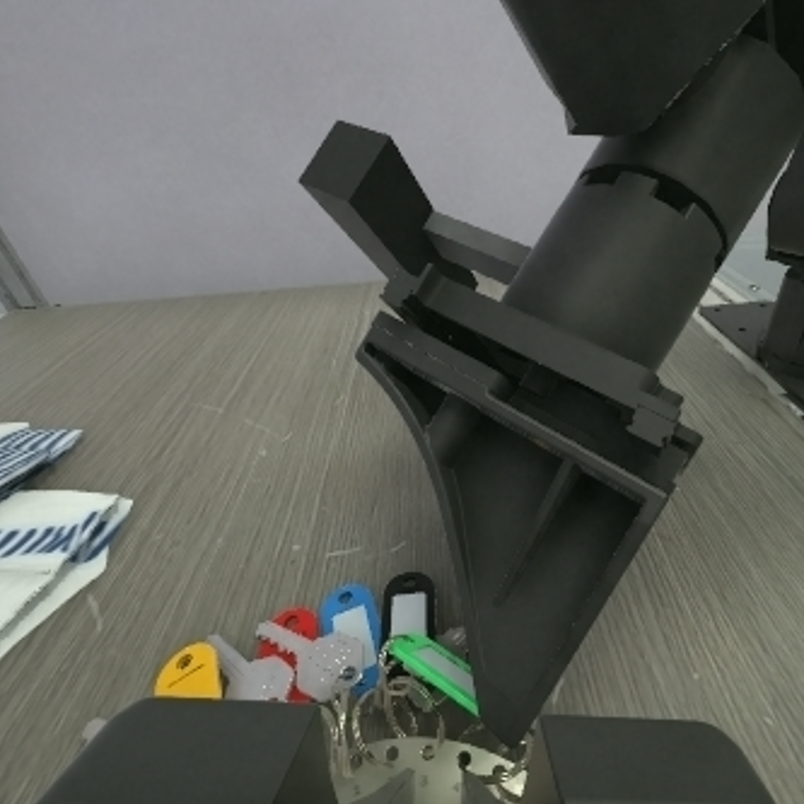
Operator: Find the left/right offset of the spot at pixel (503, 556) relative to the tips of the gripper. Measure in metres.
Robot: 0.019 m to the right
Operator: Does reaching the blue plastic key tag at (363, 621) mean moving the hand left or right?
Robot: Left
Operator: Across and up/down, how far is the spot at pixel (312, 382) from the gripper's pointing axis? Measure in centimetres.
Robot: 11.1 cm to the left, 8.3 cm up
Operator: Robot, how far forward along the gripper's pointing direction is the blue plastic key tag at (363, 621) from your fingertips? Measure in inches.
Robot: Roughly 2.4 in
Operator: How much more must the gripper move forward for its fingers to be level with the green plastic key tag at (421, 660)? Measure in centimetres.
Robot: Roughly 1.7 cm
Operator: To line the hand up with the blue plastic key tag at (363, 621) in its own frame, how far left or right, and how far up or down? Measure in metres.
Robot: 0.034 m to the left, 0.010 m up
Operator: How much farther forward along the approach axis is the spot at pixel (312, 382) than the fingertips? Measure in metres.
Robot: Roughly 0.248 m
